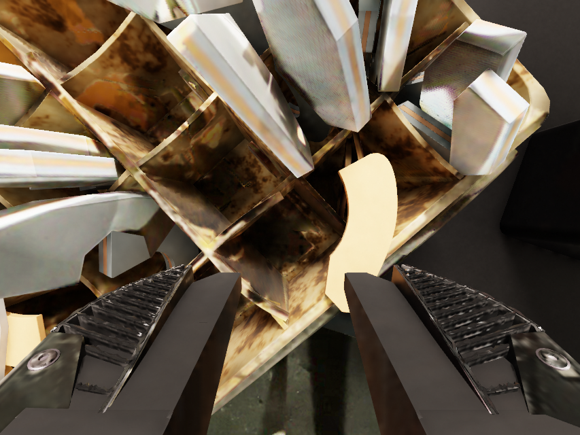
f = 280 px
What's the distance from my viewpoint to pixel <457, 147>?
15.7 centimeters
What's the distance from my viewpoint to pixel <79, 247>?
15.5 centimeters
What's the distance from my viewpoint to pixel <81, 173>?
14.8 centimeters
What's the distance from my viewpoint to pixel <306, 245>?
28.1 centimeters
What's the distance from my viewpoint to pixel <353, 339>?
65.4 centimeters
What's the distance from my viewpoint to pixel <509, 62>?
11.9 centimeters
